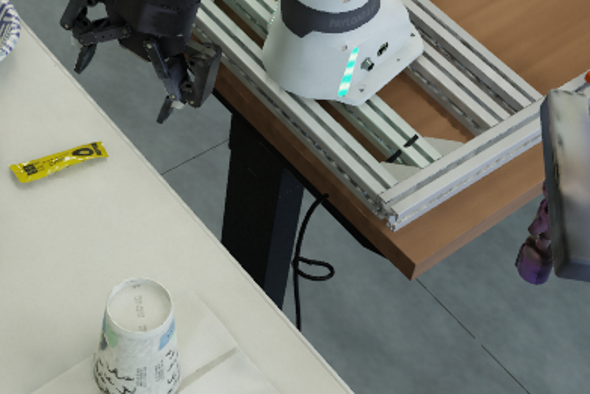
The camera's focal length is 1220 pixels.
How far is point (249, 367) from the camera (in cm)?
119.7
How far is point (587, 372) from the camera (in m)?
2.244
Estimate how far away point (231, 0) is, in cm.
172.2
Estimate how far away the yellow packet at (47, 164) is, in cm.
139.1
